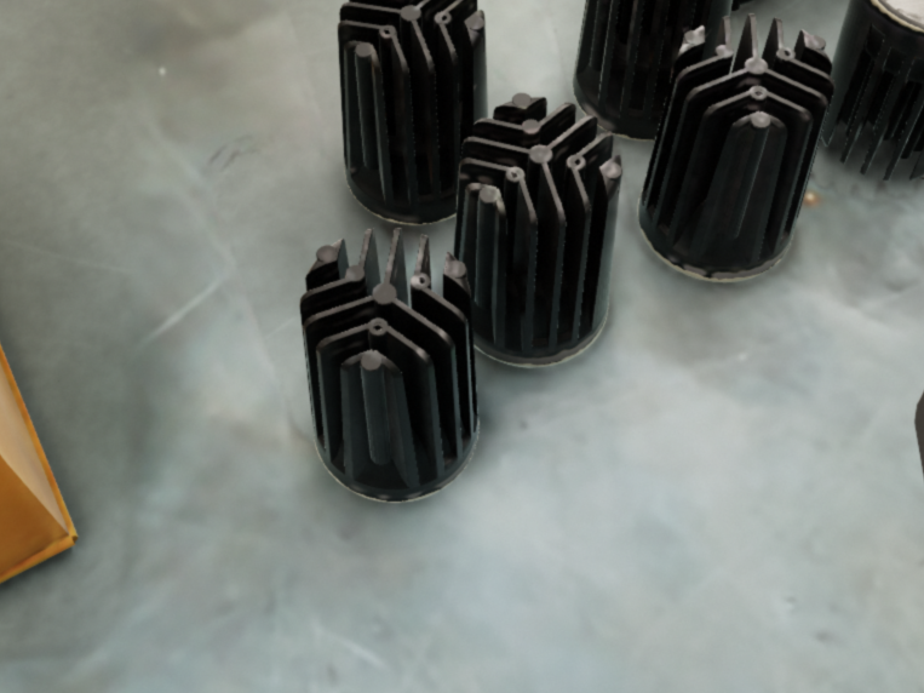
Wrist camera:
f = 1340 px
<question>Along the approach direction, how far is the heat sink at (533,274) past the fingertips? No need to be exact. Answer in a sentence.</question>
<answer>In the pointing direction, the distance still to close between the jaws and the heat sink at (533,274) is 18 cm.</answer>
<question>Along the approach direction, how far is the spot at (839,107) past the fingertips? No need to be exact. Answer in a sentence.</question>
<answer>In the pointing direction, the distance still to close between the jaws and the spot at (839,107) is 25 cm.</answer>
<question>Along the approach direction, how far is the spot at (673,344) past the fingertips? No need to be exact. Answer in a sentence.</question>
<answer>In the pointing direction, the distance still to close between the jaws and the spot at (673,344) is 19 cm.</answer>
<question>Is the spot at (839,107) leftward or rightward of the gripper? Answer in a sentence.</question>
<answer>To reach the spot at (839,107), the hand has to go right.</answer>
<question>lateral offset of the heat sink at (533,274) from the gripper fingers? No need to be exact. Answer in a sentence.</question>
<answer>In the left-right direction, the heat sink at (533,274) is displaced from the claw by 4 cm right.</answer>
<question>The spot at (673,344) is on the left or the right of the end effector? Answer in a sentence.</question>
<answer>Relative to the gripper, the spot at (673,344) is on the right.</answer>
